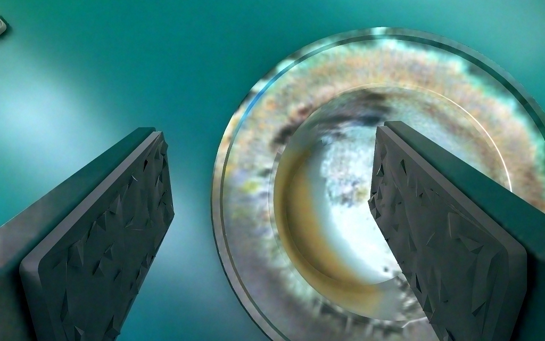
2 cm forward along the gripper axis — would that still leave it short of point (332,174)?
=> Yes.
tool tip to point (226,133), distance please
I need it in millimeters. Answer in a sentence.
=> The distance from the fingertips to point (226,133) is 19 mm.
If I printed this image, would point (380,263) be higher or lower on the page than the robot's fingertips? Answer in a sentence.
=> In the image, point (380,263) appears lower than the robot's fingertips.
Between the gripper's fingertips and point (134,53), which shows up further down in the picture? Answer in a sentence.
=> The gripper's fingertips are further down in the picture.
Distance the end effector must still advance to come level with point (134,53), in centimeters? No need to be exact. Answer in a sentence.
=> Counting only the direction the gripper points, point (134,53) is ahead of the jaw tips by 7 cm.
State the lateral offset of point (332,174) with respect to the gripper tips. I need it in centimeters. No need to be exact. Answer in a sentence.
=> The horizontal offset in the image from the tool tip to point (332,174) is 2 cm right.
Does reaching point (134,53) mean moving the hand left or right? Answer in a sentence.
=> Compared with the jaws, point (134,53) is off to the left.
